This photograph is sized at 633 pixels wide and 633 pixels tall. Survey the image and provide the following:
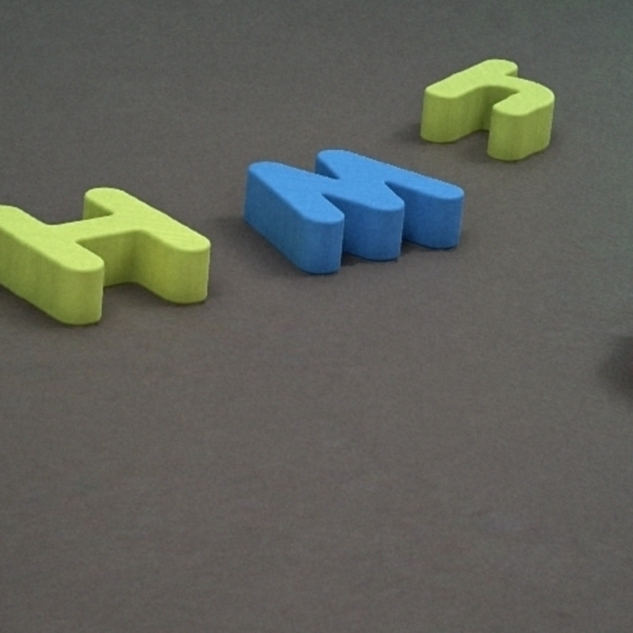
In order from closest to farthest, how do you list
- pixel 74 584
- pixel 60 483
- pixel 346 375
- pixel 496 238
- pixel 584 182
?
pixel 74 584
pixel 60 483
pixel 346 375
pixel 496 238
pixel 584 182

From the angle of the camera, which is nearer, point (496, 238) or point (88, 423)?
point (88, 423)

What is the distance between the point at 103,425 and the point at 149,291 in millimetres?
58

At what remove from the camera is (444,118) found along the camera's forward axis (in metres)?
0.590

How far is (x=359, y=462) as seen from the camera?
1.458 feet

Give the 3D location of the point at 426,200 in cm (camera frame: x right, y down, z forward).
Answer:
(2.0, -2.2, 53.1)

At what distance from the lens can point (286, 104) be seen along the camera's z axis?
0.609 metres

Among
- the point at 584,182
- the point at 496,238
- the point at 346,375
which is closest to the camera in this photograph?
the point at 346,375

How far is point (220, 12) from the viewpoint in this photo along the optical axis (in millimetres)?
670

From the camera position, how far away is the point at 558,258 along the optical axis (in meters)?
0.536

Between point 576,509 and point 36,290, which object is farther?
point 36,290

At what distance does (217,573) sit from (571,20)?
0.313m

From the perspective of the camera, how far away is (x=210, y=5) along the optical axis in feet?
2.213

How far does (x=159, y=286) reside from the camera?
1.638ft

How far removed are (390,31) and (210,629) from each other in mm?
300

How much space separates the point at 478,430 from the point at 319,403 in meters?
0.026

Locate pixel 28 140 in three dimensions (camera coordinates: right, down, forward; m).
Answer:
(-0.058, -0.035, 0.573)

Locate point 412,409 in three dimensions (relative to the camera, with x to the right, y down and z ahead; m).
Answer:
(0.016, 0.015, 0.465)

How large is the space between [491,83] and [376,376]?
0.139 m

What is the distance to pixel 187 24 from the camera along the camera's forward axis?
25.91 inches

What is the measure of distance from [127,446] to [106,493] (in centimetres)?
1.7

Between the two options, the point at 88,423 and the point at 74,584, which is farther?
the point at 88,423

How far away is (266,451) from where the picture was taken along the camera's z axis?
17.51 inches
